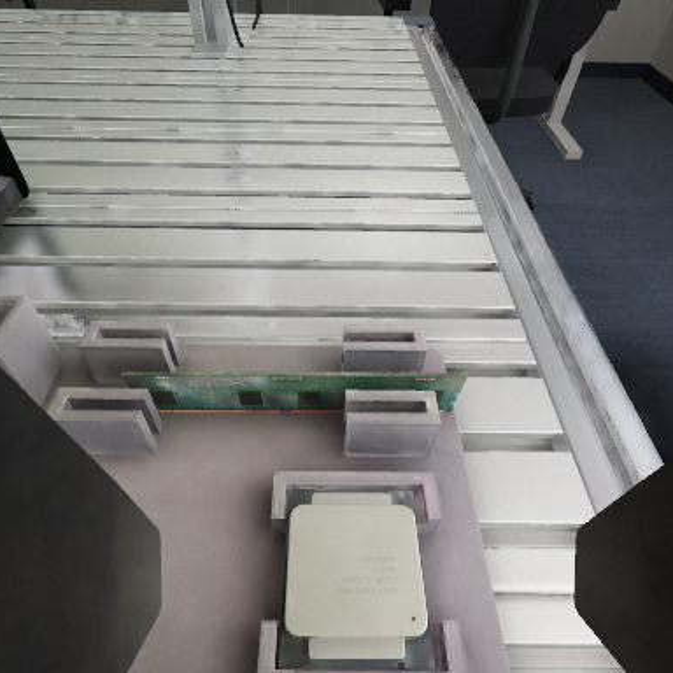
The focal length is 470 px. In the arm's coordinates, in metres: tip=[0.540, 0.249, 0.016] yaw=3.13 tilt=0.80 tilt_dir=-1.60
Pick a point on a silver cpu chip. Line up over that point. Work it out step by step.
Silver cpu chip: at (347, 579)
Going straight down, the gripper lands at: (341, 670)
Error right in the picture ≈ 0.003 m
Error up in the picture ≈ 0.022 m
Picture right, in the arm's axes = (cos(yaw), sin(yaw)) = (cos(3.13), sin(3.13)) = (-1.000, 0.012)
Picture up, in the arm's axes = (-sin(yaw), cos(yaw)) = (-0.012, -1.000)
Move = error right · picture right + error up · picture up = 0.003 · (-1.000, 0.012) + 0.022 · (-0.012, -1.000) = (-0.003, -0.022) m
Goal = tip + move = (0.540, 0.249) + (-0.003, -0.022) = (0.537, 0.227) m
Distance to move = √((-0.003)² + (-0.022)²) = 0.022 m
Lined up before the move (within 0.02 m)? 0.022 ≥ 0.02, so no
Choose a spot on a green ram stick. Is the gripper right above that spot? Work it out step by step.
Green ram stick: at (328, 388)
Going straight down, the gripper lands at: (341, 670)
Error right in the picture ≈ -0.003 m
Error up in the picture ≈ 0.092 m
Picture right, in the arm's axes = (cos(yaw), sin(yaw)) = (cos(3.13), sin(3.13)) = (-1.000, 0.012)
Picture up, in the arm's axes = (-sin(yaw), cos(yaw)) = (-0.012, -1.000)
Move = error right · picture right + error up · picture up = -0.003 · (-1.000, 0.012) + 0.092 · (-0.012, -1.000) = (0.002, -0.092) m
Goal = tip + move = (0.540, 0.249) + (0.002, -0.092) = (0.542, 0.157) m
Distance to move = √(0.002² + (-0.092)²) = 0.092 m
Lined up (within 0.02 m)? 0.092 ≥ 0.02, so no
